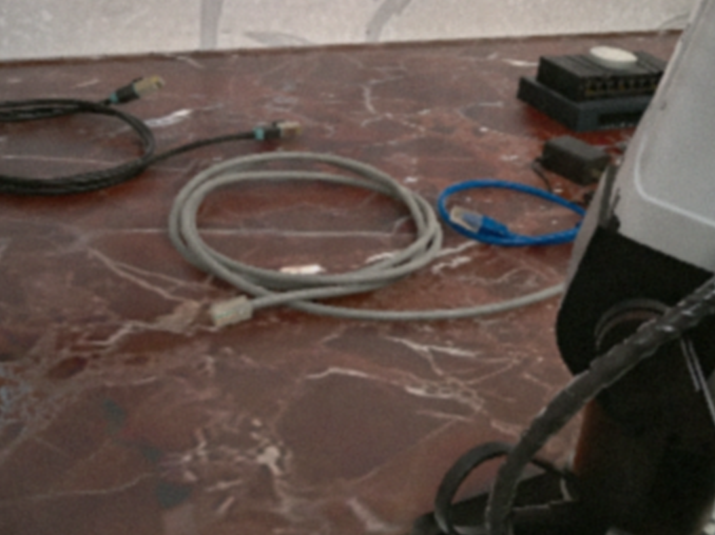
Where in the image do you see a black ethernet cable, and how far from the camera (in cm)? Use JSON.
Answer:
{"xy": [47, 186], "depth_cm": 70.6}

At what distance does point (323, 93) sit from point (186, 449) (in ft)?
1.773

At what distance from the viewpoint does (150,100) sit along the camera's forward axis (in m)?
0.898

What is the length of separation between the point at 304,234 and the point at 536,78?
15.53 inches

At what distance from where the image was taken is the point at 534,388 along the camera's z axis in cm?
55.2

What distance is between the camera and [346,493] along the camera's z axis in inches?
18.39

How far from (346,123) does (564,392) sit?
1.956 ft

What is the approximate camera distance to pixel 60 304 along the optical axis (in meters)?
0.590

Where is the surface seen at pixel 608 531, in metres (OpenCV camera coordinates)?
(0.104, 0.110, 0.406)

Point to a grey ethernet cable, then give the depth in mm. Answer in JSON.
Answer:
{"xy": [254, 283], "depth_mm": 622}

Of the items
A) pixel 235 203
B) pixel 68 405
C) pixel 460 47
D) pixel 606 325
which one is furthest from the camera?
pixel 460 47

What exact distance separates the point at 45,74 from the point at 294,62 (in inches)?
9.79

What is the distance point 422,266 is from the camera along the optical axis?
650 mm

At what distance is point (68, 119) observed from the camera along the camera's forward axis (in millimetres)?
840

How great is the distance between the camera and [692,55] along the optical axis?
0.324 metres

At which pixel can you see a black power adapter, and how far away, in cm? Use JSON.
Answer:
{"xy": [566, 163], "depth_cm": 81.6}

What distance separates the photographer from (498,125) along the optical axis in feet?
3.048

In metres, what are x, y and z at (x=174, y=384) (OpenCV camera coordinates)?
(-0.095, 0.061, 0.531)

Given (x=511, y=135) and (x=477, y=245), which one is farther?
(x=511, y=135)

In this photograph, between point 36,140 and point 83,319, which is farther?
point 36,140

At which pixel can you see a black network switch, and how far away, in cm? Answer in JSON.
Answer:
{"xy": [576, 70], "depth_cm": 93.3}
